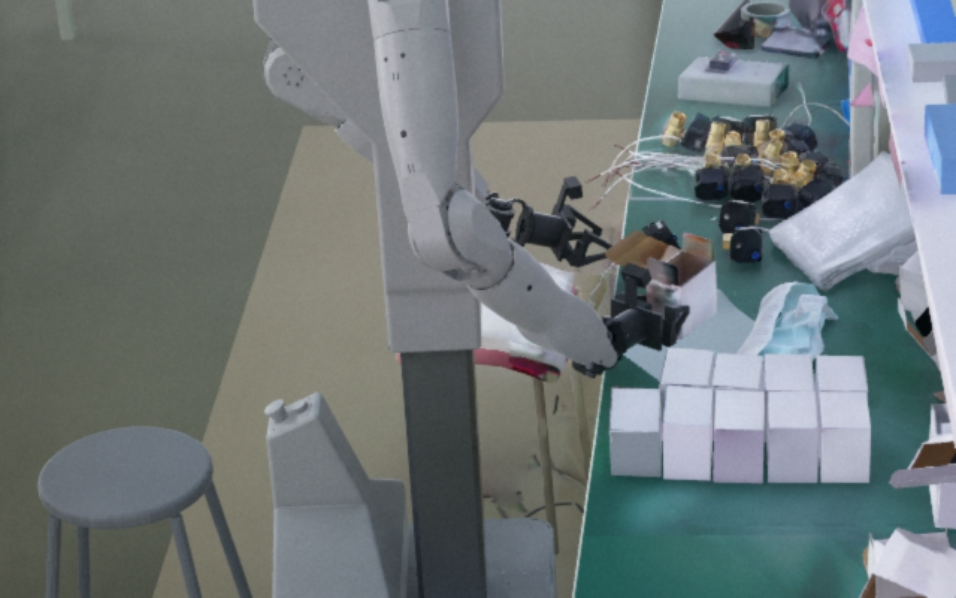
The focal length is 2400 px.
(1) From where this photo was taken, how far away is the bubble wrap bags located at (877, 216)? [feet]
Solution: About 14.0ft from the camera.
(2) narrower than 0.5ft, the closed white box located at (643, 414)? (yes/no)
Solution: Yes
